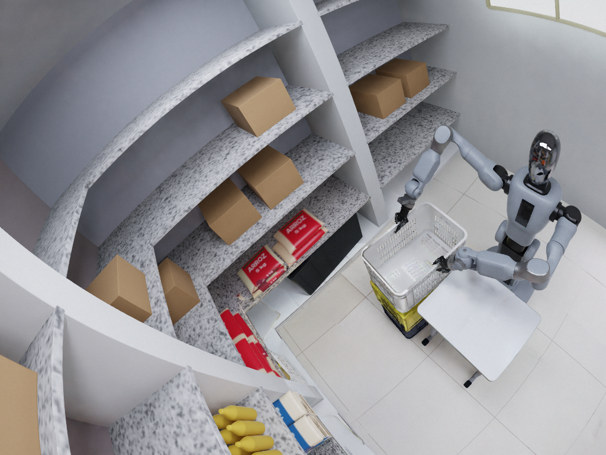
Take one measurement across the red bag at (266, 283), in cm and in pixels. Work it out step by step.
True size ≈ 36.6 cm
Edge pixels: (253, 297), (285, 266)
Size in pixels = sqrt((285 - 253)^2 + (297 - 266)^2) = 45 px
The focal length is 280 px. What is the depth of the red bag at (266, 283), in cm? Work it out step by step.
Depth = focal length * true size / size in pixels = 280 * 36.6 / 45 = 227.7 cm
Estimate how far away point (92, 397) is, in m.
0.662
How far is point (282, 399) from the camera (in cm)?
141.9
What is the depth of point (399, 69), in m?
2.114
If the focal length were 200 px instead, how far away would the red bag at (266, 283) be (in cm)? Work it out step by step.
Depth = focal length * true size / size in pixels = 200 * 36.6 / 45 = 162.7 cm
